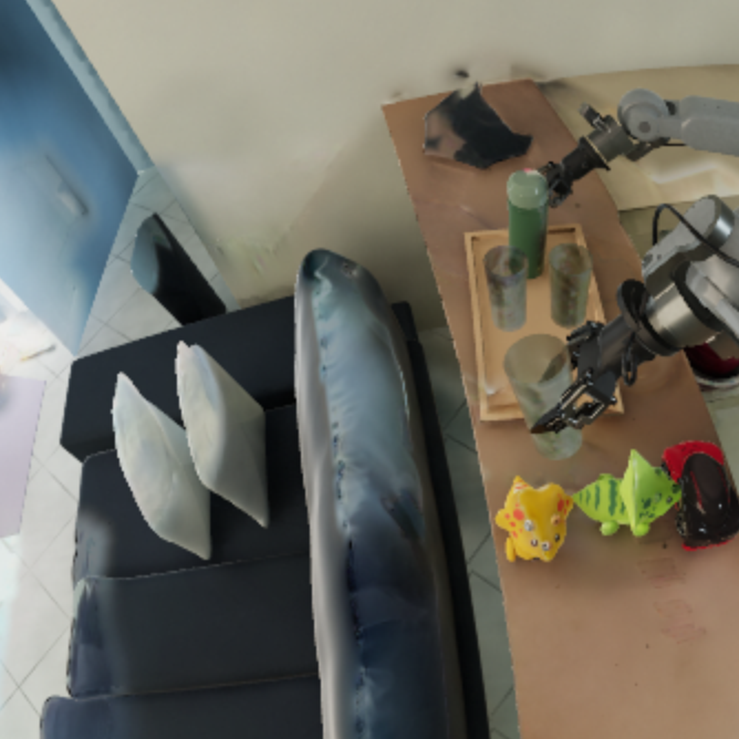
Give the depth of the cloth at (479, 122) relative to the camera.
Around 4.6 ft.
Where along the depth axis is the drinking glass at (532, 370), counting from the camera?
Roughly 2.3 ft from the viewpoint.
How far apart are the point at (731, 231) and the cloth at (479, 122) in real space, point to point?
3.5 ft or so.
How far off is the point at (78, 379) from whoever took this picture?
Looks like 6.6 ft.
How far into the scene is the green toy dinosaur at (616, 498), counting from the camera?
The green toy dinosaur at (616, 498) sits about 2.7 ft away.
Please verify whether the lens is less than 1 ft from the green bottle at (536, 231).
No.
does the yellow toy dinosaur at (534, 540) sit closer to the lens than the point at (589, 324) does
No.
